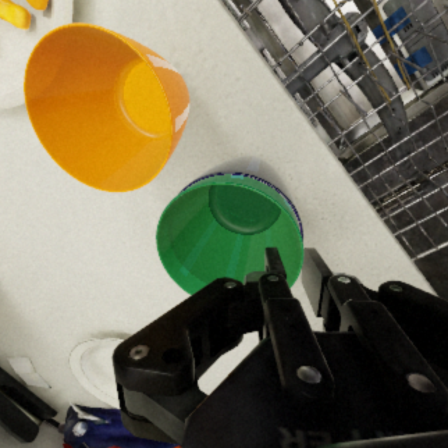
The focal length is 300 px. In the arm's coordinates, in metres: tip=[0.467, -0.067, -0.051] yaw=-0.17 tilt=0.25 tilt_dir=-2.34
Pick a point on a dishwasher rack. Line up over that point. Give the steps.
Dishwasher rack: pixel (313, 22)
Spot straight below the gripper: (288, 256)
Error right in the image ≈ 0.021 m
Error up in the image ≈ 0.140 m
Image right, in the arm's axes = (cos(yaw), sin(yaw)) = (cos(-0.17), sin(-0.17)) = (0.986, -0.169)
Image up, in the arm's axes = (-sin(yaw), cos(yaw)) = (0.169, 0.986)
Move = error right × image right + error up × image up = 0.021 × (0.986, -0.169) + 0.140 × (0.169, 0.986) = (0.044, 0.134) m
Target = tip + move = (0.467, -0.067) + (0.044, 0.134) = (0.511, 0.067) m
Length of the move = √(0.044² + 0.134²) = 0.141 m
Lined up before moving (within 0.02 m)? 0.141 ≥ 0.02, so no
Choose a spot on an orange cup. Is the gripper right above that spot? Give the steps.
Orange cup: pixel (109, 146)
Spot straight below the gripper: (288, 256)
Error right in the image ≈ -0.122 m
Error up in the image ≈ 0.052 m
Image right, in the arm's axes = (cos(yaw), sin(yaw)) = (cos(-0.17), sin(-0.17)) = (0.986, -0.169)
Image up, in the arm's axes = (-sin(yaw), cos(yaw)) = (0.169, 0.986)
Move = error right × image right + error up × image up = -0.122 × (0.986, -0.169) + 0.052 × (0.169, 0.986) = (-0.112, 0.072) m
Target = tip + move = (0.467, -0.067) + (-0.112, 0.072) = (0.355, 0.005) m
Length of the move = √((-0.112)² + 0.072²) = 0.133 m
Lined up (within 0.02 m)? 0.133 ≥ 0.02, so no
